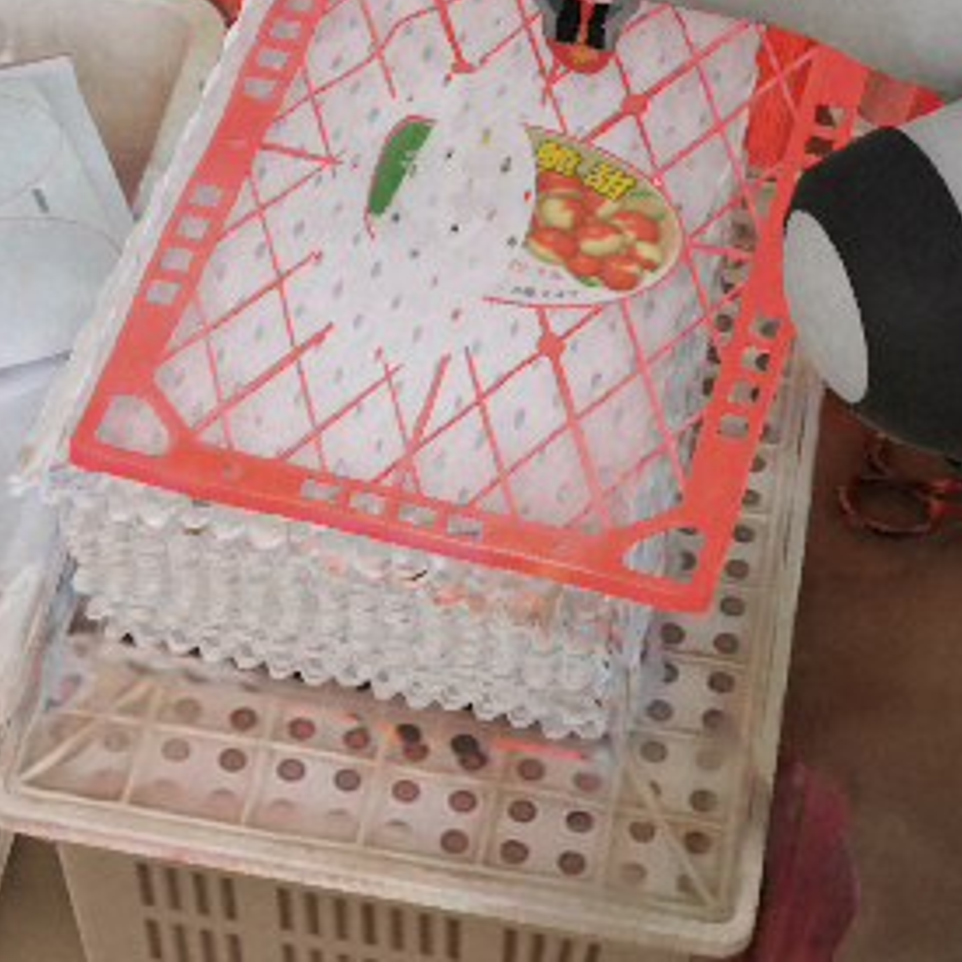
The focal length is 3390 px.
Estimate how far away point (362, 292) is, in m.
1.572
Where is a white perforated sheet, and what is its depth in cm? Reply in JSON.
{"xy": [491, 320], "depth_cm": 156.4}
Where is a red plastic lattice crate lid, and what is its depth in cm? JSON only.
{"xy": [844, 75], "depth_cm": 168.3}
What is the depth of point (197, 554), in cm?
157.2
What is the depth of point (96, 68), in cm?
197.2
